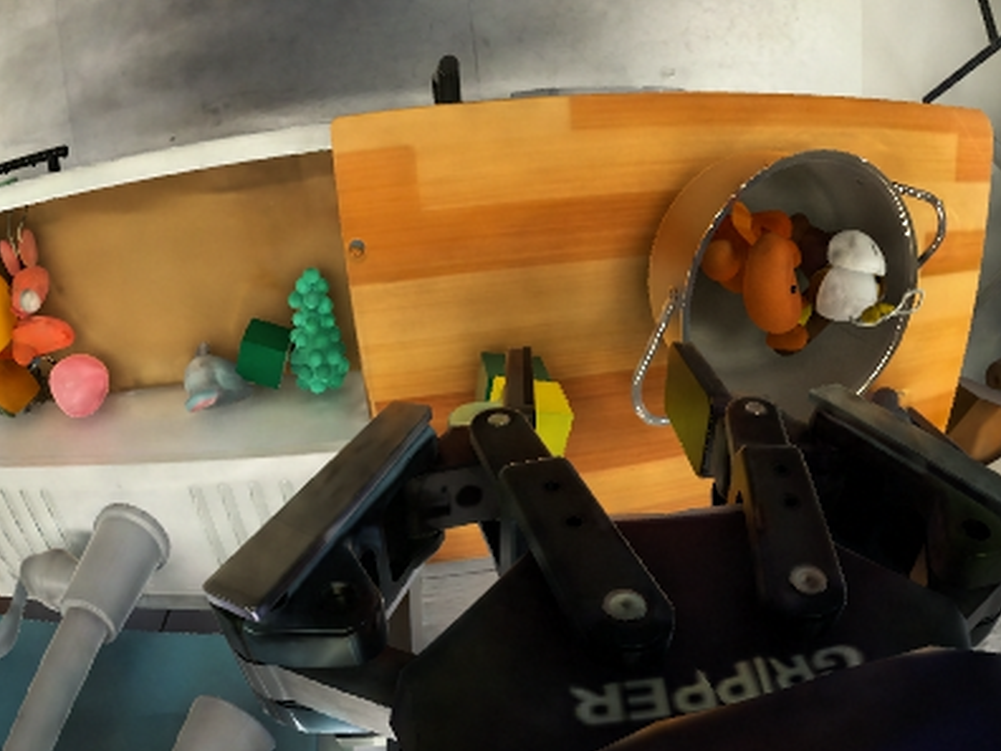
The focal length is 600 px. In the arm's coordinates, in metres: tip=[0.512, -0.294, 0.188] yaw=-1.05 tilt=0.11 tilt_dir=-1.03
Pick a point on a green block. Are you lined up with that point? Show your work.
Green block: at (254, 355)
Spot straight below the gripper: (527, 263)
Gap right in the image ≈ -0.157 m
Gap up in the image ≈ -0.066 m
Image right, in the arm's axes = (cos(yaw), sin(yaw)) = (cos(-1.05), sin(-1.05)) = (0.498, -0.867)
Image up, in the arm's axes = (-sin(yaw), cos(yaw)) = (0.867, 0.498)
Move = gap right × image right + gap up × image up = -0.157 × (0.498, -0.867) + (-0.066) × (0.867, 0.498) = (-0.135, 0.103) m
Target = tip + move = (0.512, -0.294) + (-0.135, 0.103) = (0.377, -0.191) m
Length of the move = √((-0.135)² + 0.103²) = 0.170 m
Lined up (within 0.02 m)? 0.170 ≥ 0.02, so no
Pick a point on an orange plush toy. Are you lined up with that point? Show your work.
Orange plush toy: at (759, 271)
Spot straight below the gripper: (527, 263)
Gap right in the image ≈ 0.083 m
Gap up in the image ≈ 0.009 m
Image right, in the arm's axes = (cos(yaw), sin(yaw)) = (cos(-1.05), sin(-1.05)) = (0.498, -0.867)
Image up, in the arm's axes = (-sin(yaw), cos(yaw)) = (0.867, 0.498)
Move = gap right × image right + gap up × image up = 0.083 × (0.498, -0.867) + 0.009 × (0.867, 0.498) = (0.049, -0.067) m
Target = tip + move = (0.512, -0.294) + (0.049, -0.067) = (0.561, -0.361) m
Length of the move = √(0.049² + (-0.067)²) = 0.083 m
Lined up (within 0.02 m)? 0.083 ≥ 0.02, so no
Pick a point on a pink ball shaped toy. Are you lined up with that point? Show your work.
Pink ball shaped toy: at (79, 383)
Spot straight below the gripper: (527, 263)
Gap right in the image ≈ -0.280 m
Gap up in the image ≈ -0.072 m
Image right, in the arm's axes = (cos(yaw), sin(yaw)) = (cos(-1.05), sin(-1.05)) = (0.498, -0.867)
Image up, in the arm's axes = (-sin(yaw), cos(yaw)) = (0.867, 0.498)
Move = gap right × image right + gap up × image up = -0.280 × (0.498, -0.867) + (-0.072) × (0.867, 0.498) = (-0.202, 0.207) m
Target = tip + move = (0.512, -0.294) + (-0.202, 0.207) = (0.310, -0.087) m
Length of the move = √((-0.202)² + 0.207²) = 0.289 m
Lined up (within 0.02 m)? 0.289 ≥ 0.02, so no
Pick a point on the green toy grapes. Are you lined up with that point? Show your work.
Green toy grapes: at (312, 335)
Spot straight below the gripper: (527, 263)
Gap right in the image ≈ -0.118 m
Gap up in the image ≈ -0.055 m
Image right, in the arm's axes = (cos(yaw), sin(yaw)) = (cos(-1.05), sin(-1.05)) = (0.498, -0.867)
Image up, in the arm's axes = (-sin(yaw), cos(yaw)) = (0.867, 0.498)
Move = gap right × image right + gap up × image up = -0.118 × (0.498, -0.867) + (-0.055) × (0.867, 0.498) = (-0.106, 0.075) m
Target = tip + move = (0.512, -0.294) + (-0.106, 0.075) = (0.406, -0.219) m
Length of the move = √((-0.106)² + 0.075²) = 0.130 m
Lined up (within 0.02 m)? 0.130 ≥ 0.02, so no
